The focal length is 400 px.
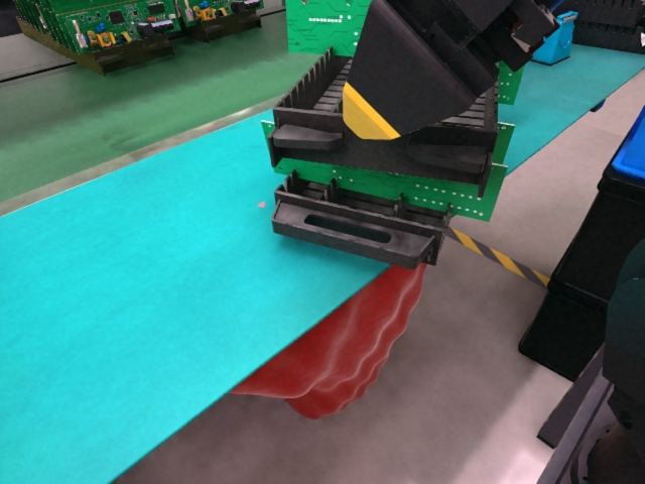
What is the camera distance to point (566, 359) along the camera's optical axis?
0.954 meters

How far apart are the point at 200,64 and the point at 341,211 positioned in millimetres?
553

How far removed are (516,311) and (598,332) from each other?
28.3cm

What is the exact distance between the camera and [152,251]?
0.340 meters

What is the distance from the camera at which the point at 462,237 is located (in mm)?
1377

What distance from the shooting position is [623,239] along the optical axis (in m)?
0.726

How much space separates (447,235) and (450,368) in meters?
0.516

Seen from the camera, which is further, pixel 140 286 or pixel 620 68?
pixel 620 68

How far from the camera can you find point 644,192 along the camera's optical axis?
2.157 feet

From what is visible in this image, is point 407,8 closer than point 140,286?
Yes

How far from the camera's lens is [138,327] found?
0.926ft

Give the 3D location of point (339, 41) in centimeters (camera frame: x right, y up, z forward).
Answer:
(1.4, 17.2, 34.6)

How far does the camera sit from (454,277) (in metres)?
1.243

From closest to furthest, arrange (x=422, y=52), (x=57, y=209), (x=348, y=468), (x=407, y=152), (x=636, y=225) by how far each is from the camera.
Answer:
(x=422, y=52), (x=407, y=152), (x=57, y=209), (x=636, y=225), (x=348, y=468)

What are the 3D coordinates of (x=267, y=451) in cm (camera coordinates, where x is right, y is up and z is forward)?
(-12.1, -45.9, 88.4)

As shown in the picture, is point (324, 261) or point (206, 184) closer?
point (324, 261)

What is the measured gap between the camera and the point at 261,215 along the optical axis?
0.372 m

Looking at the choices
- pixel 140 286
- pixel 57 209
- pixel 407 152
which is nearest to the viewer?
pixel 407 152

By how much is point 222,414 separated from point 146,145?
0.691 m

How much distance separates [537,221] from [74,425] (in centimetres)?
150.9

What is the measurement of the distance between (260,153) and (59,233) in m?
0.211

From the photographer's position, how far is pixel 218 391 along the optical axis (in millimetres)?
244

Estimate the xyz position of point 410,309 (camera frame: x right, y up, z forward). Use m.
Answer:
(0.141, -0.107, 0.644)
